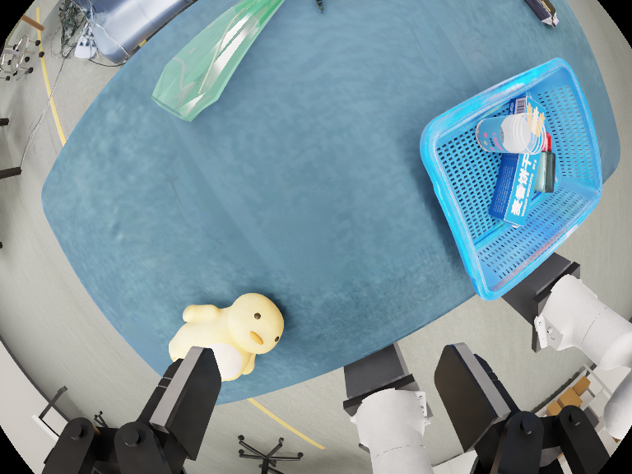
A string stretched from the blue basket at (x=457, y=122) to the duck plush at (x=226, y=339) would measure 41.4 cm.
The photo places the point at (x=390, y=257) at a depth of 38.4 cm.
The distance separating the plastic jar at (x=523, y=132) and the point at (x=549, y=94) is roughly 16.7 cm.
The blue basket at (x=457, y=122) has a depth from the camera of 22.7 cm.
